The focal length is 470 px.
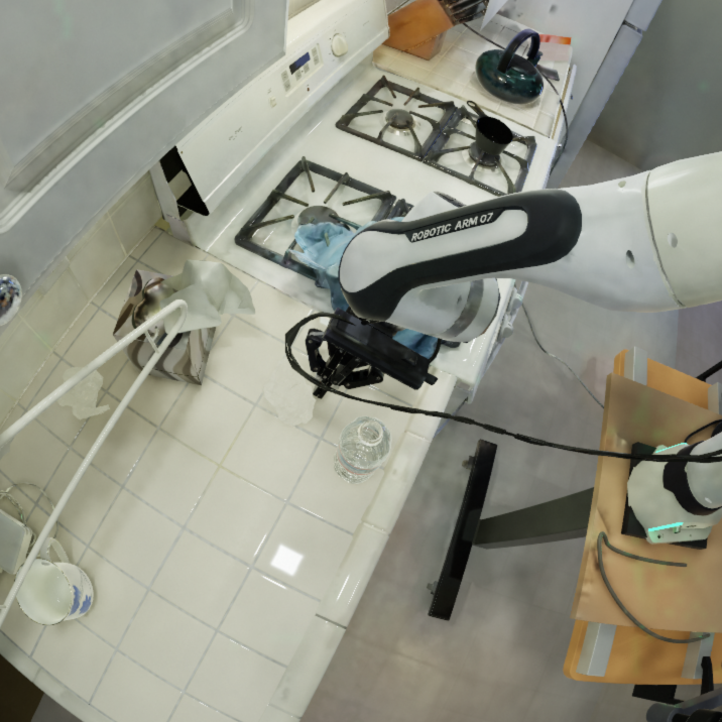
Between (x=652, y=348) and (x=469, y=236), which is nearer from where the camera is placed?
(x=469, y=236)

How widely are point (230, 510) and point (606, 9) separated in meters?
1.89

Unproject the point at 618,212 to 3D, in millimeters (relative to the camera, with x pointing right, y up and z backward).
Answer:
(179, 100, -284)

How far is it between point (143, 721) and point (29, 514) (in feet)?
1.14

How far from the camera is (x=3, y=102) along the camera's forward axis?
15.7cm

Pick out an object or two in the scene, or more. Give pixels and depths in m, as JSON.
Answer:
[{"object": "white mug", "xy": [52, 604], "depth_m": 0.528}, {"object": "burner grate", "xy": [440, 146], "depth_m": 1.010}, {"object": "dark kettle", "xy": [498, 78], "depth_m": 1.055}, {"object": "white hanger", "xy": [1, 442], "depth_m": 0.263}]

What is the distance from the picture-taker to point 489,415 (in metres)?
1.75

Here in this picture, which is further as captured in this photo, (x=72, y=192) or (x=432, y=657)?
(x=432, y=657)

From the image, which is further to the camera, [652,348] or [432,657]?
[652,348]

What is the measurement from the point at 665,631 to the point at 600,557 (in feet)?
0.90

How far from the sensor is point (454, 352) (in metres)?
0.80

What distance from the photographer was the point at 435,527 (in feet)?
5.11

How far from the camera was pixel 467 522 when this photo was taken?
4.870ft

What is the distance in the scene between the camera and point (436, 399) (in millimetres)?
755

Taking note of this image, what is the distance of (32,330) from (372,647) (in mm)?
1341

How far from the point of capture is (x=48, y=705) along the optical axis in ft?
3.60

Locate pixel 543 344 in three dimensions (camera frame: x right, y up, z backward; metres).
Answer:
(0.766, 0.059, -1.902)

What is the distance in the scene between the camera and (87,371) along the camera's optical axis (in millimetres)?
338
